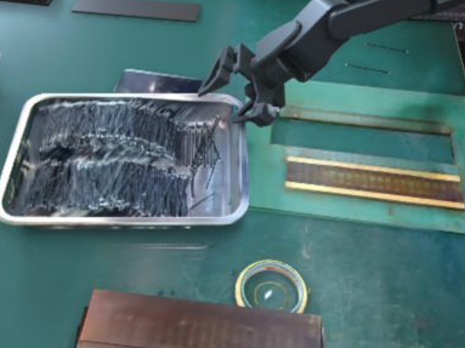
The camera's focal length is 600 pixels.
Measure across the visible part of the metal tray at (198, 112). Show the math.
Physical span ≈ 37.0 cm
Edge pixels: (6, 160), (247, 160)
Span in pixels = 247 - 6 = 241 px
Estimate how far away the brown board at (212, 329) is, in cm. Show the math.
Physical span ≈ 27.0 cm
Edge pixels: (86, 315), (320, 342)
Span in pixels = √((320 - 86)² + (342 - 315)²) = 236 px
Distance = focal length × physical span / span in pixels = 600 × 27.0 / 236 = 68.6 cm
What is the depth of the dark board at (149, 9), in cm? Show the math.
Physical span ≈ 26.8 cm
Edge pixels: (75, 3), (197, 13)
Span in pixels = √((197 - 75)² + (13 - 3)²) = 122 px
Distance = focal length × physical span / span in pixels = 600 × 26.8 / 122 = 131.8 cm
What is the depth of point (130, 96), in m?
1.01
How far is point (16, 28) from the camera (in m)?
1.24
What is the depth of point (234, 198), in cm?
89.4
